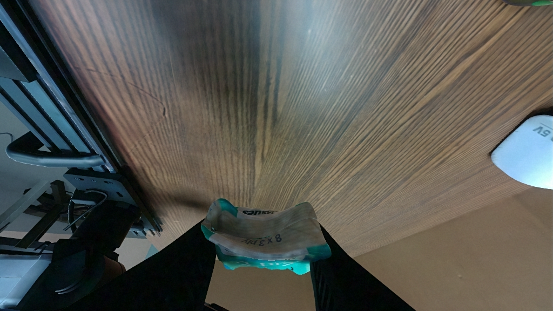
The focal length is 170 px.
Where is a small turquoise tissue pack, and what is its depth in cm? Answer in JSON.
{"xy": [272, 232], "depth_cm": 6.6}
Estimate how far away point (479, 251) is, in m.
0.38
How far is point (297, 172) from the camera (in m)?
0.28
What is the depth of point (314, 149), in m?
0.24
